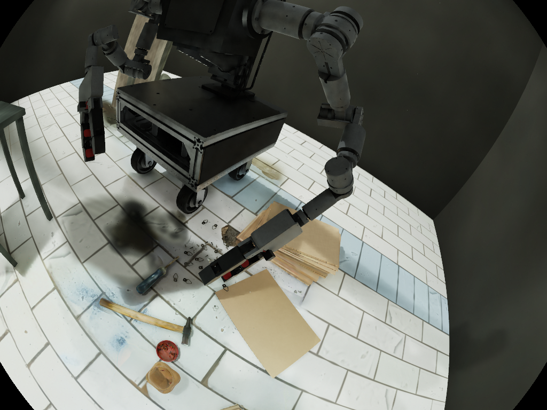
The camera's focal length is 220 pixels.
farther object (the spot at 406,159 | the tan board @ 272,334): the spot at 406,159
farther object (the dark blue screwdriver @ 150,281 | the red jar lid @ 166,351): the dark blue screwdriver
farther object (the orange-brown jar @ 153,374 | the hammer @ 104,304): the hammer
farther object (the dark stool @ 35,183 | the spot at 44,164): the spot at 44,164
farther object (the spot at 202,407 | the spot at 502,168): the spot at 502,168
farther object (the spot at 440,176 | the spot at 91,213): the spot at 440,176
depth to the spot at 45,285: 0.382m
